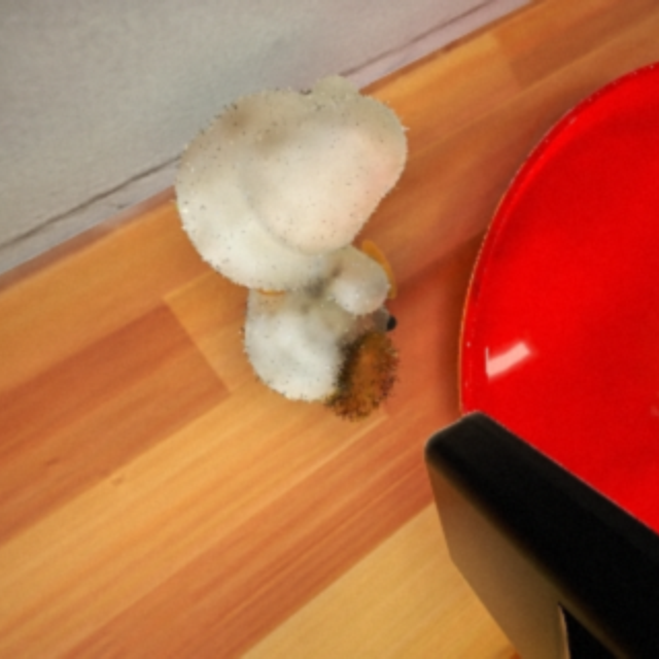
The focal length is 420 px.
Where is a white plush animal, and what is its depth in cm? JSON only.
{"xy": [305, 159], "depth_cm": 6.1}
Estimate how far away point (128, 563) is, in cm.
10.3
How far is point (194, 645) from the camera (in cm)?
10.8
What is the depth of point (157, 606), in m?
0.105
